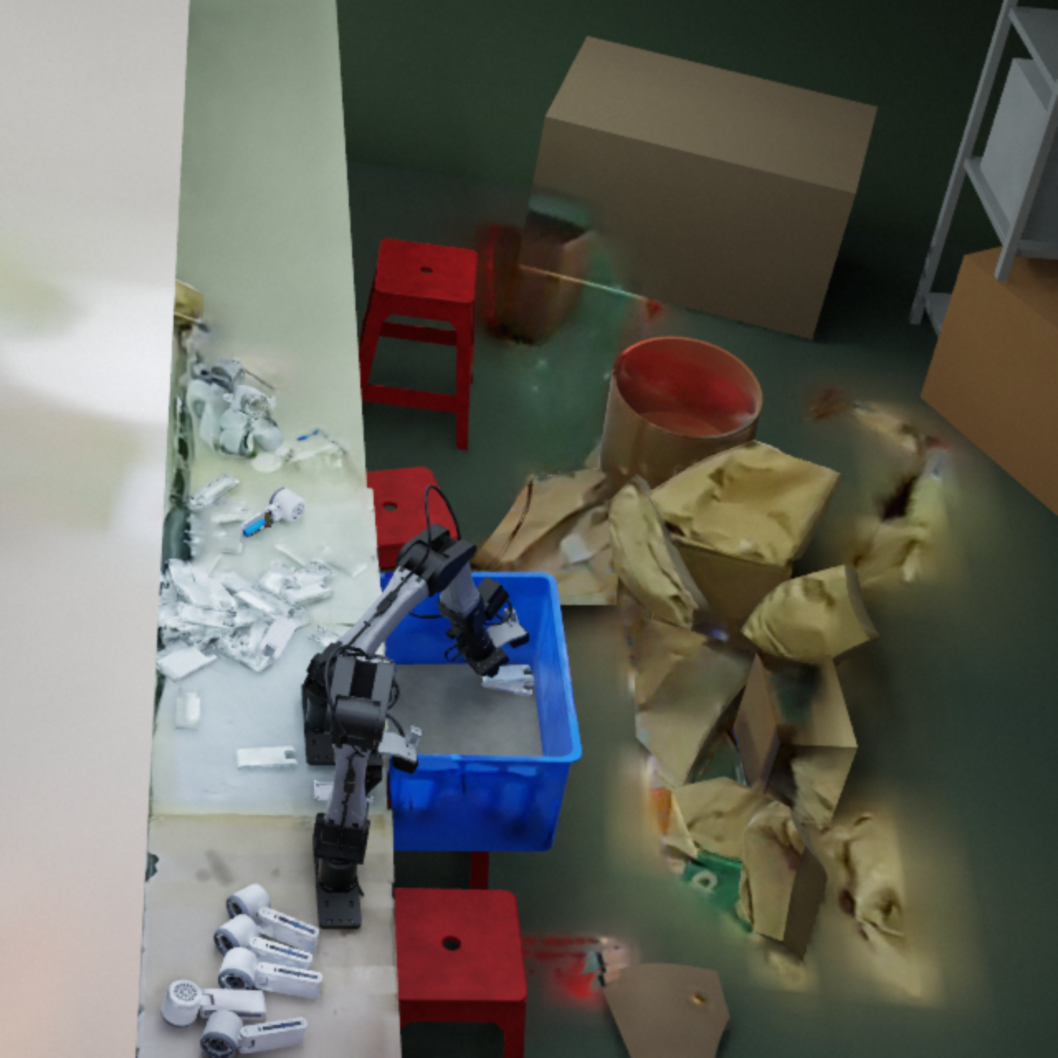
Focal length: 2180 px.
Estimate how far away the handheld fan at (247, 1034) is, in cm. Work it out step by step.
Real span: about 15.8 cm
Edges: (203, 1034), (305, 1034)
Apparent span = 305 - 203 = 102 px
Distance = focal length * real span / apparent span = 2180 * 15.8 / 102 = 337.7 cm
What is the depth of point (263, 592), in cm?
414.6
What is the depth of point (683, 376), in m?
5.773
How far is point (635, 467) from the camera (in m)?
5.510
